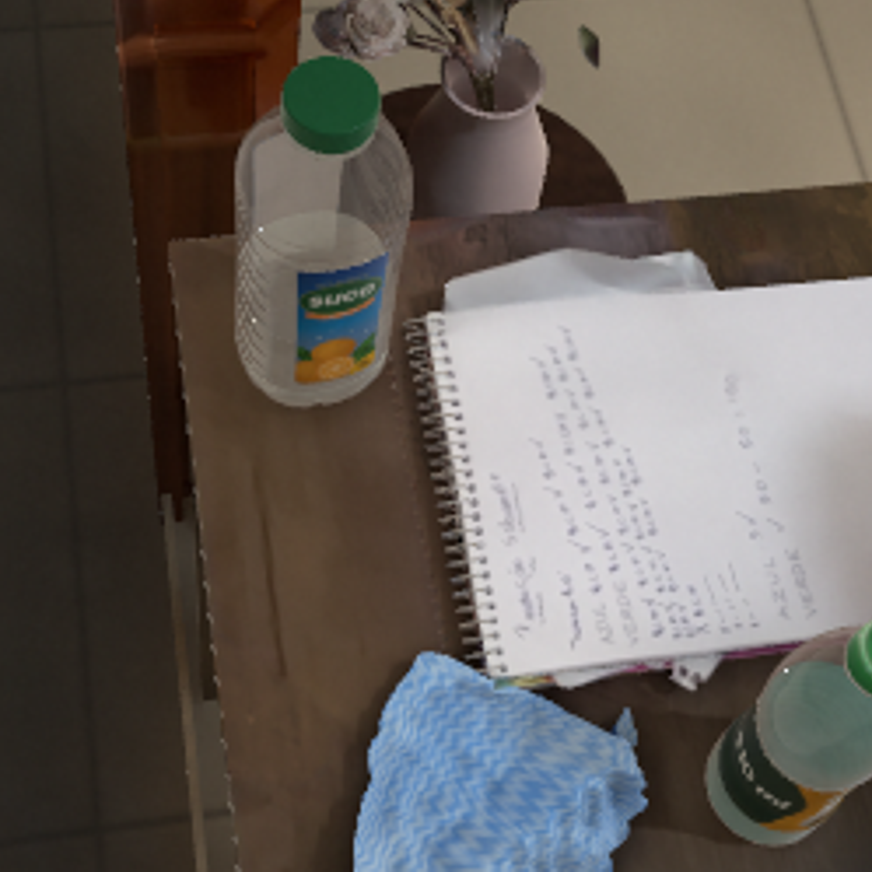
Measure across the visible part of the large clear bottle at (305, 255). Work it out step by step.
Real size ≈ 8.2 cm
Edge pixels: (234, 255), (401, 255)
Size in pixels = 401 - 234 = 167 px
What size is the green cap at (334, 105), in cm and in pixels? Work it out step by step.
Real size ≈ 4.3 cm
Edge pixels: (281, 105), (380, 105)
Size in pixels = 380 - 281 = 99 px
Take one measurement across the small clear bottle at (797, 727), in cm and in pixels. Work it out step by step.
Real size ≈ 5.6 cm
Edge pixels: (763, 693), (857, 787)
Size in pixels = √((857 - 763)² + (787 - 693)²) = 133 px
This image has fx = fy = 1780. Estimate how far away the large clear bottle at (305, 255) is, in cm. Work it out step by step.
Distance from the camera = focal length × real size / size in pixels = 1780 × 8.2 / 167 = 87.4 cm
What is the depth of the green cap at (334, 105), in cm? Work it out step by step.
Distance from the camera = focal length × real size / size in pixels = 1780 × 4.3 / 99 = 77.3 cm
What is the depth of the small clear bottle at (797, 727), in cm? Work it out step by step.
Distance from the camera = focal length × real size / size in pixels = 1780 × 5.6 / 133 = 74.9 cm
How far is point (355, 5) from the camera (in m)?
1.17
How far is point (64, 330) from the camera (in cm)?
180.9
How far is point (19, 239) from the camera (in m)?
1.85
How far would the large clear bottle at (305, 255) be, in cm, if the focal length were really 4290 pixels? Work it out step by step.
Distance from the camera = focal length × real size / size in pixels = 4290 × 8.2 / 167 = 210.6 cm
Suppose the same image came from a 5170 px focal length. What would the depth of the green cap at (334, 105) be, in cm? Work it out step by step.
Distance from the camera = focal length × real size / size in pixels = 5170 × 4.3 / 99 = 224.6 cm
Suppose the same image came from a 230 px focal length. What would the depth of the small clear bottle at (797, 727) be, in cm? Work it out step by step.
Distance from the camera = focal length × real size / size in pixels = 230 × 5.6 / 133 = 9.7 cm
